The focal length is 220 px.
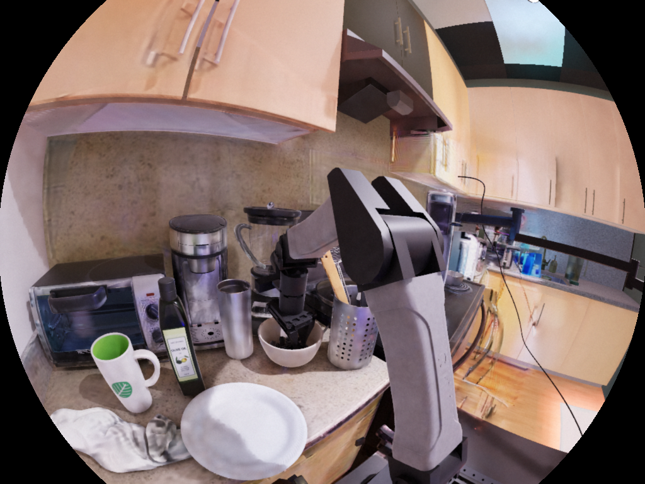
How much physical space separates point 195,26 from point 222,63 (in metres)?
0.12

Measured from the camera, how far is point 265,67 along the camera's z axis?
15.59 inches

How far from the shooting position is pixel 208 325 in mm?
557

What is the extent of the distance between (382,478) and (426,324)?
0.986ft

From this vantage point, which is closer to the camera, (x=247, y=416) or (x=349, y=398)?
(x=247, y=416)

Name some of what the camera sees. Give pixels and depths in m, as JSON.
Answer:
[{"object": "dark bottle", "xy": [179, 344], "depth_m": 0.304}, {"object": "white plate", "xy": [241, 428], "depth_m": 0.276}, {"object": "cabinet door", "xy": [291, 81], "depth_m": 0.449}, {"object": "white mug", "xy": [128, 388], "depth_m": 0.217}]

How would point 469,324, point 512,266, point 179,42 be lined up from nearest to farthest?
point 179,42 < point 469,324 < point 512,266

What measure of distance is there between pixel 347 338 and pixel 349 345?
0.063 ft

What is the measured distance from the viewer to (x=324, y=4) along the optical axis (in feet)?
1.39

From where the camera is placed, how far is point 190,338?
1.046ft

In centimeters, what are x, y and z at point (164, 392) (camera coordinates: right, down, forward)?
(-32.9, 31.2, 30.6)

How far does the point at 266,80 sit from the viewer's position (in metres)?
0.41

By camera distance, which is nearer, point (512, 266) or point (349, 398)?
point (349, 398)

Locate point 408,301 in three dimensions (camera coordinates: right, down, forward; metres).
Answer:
(0.068, 0.047, 0.163)

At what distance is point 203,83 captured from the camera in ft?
1.06

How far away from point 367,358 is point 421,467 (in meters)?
0.37

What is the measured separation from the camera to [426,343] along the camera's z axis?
0.515 ft

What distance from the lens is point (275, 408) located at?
33.9cm
